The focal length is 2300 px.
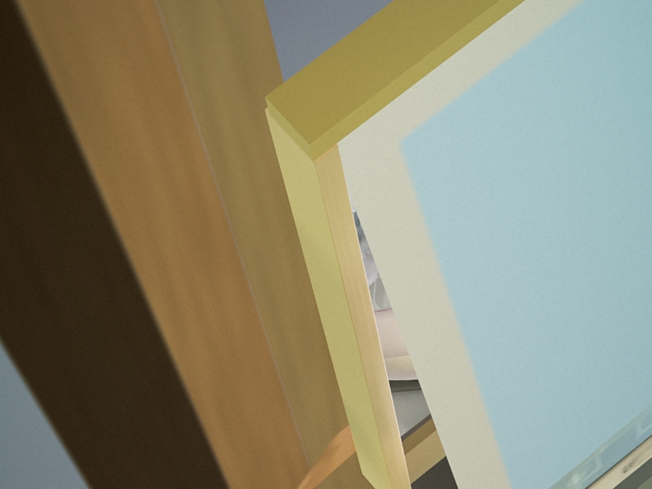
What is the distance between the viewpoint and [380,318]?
3.624m

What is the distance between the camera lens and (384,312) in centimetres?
363.2

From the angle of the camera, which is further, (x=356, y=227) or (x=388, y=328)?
(x=356, y=227)

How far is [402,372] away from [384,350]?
8.7 cm

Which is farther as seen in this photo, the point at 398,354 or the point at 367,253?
the point at 367,253

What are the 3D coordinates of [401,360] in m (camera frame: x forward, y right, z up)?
(3.639, 0.119, -0.183)

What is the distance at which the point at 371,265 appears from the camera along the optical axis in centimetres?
389.1

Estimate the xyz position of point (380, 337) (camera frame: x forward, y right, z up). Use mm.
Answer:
(3619, 86, -147)

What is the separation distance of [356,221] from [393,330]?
13.86 inches

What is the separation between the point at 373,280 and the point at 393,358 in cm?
26.3

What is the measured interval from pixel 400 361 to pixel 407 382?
170 millimetres

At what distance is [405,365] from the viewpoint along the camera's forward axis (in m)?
3.660

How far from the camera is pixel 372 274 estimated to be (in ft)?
12.723

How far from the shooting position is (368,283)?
3.864 meters

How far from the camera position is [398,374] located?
3.716 meters

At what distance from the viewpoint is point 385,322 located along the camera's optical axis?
3619 millimetres

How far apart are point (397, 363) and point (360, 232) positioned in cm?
34.2

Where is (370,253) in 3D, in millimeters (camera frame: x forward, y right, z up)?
(3914, 75, -16)

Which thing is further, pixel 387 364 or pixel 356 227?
pixel 356 227

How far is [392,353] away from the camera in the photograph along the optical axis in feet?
11.894
